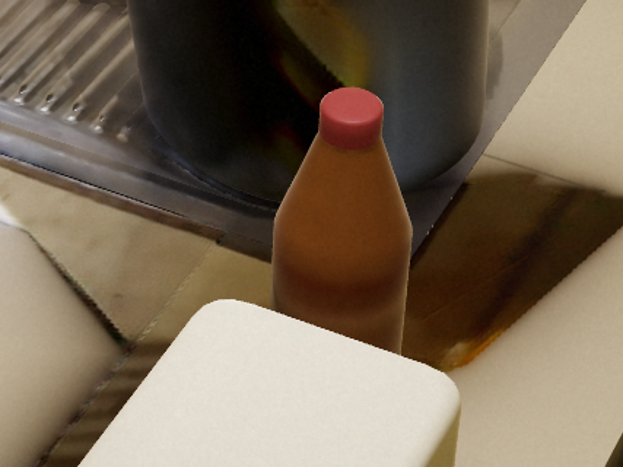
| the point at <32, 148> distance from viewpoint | 1.42 m |
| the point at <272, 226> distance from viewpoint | 1.38 m |
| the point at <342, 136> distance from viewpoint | 1.15 m |
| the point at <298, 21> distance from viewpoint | 1.31 m |
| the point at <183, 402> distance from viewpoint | 0.93 m |
